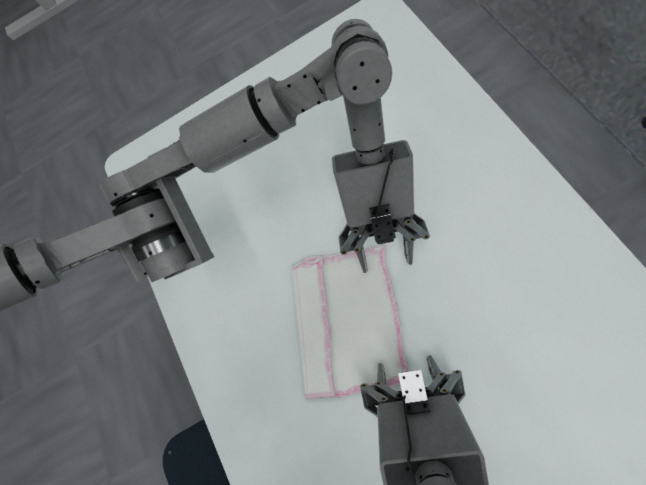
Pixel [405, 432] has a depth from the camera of 37.2 cm.
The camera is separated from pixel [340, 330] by 58.5 cm.
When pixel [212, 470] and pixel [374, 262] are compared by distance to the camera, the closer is pixel [374, 262].
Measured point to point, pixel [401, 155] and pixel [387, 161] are 1.8 cm apart.
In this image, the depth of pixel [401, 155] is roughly 42.6 cm.
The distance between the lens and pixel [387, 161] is 42.5 cm.
